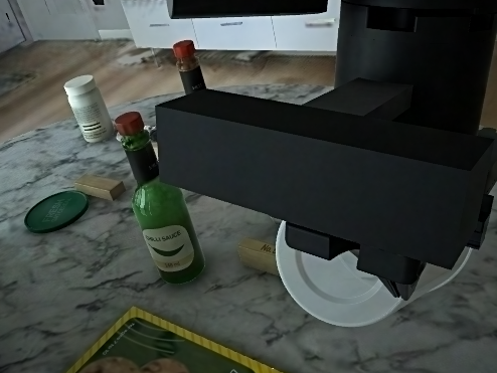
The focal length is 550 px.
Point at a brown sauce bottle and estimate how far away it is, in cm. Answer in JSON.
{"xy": [184, 65], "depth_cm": 60.5}
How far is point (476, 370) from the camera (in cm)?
39.4
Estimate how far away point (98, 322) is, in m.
0.526
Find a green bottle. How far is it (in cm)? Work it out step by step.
Position in the image: (160, 235)
Endpoints: (135, 215), (184, 199)
Span in the image = sqrt((184 - 135)**2 + (215 - 199)**2) = 52 px
Physical span ~ 4.7 cm
Depth = focal length * physical span / span in the image = 550 * 4.7 / 52 = 49.7 cm
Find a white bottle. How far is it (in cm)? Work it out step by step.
Position in the image: (89, 117)
Endpoints: (83, 93), (101, 140)
Span in the image = sqrt((101 - 83)**2 + (140 - 93)**2) = 50 px
Physical span ~ 8.0 cm
Depth = focal length * physical span / span in the image = 550 * 8.0 / 50 = 88.0 cm
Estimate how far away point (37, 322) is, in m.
0.546
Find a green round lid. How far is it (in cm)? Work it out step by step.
Position in the image: (44, 215)
Endpoints: (26, 227), (87, 196)
Span in the image = sqrt((87 - 26)**2 + (227 - 196)**2) = 68 px
Physical span ~ 8.4 cm
Depth = focal length * physical span / span in the image = 550 * 8.4 / 68 = 67.9 cm
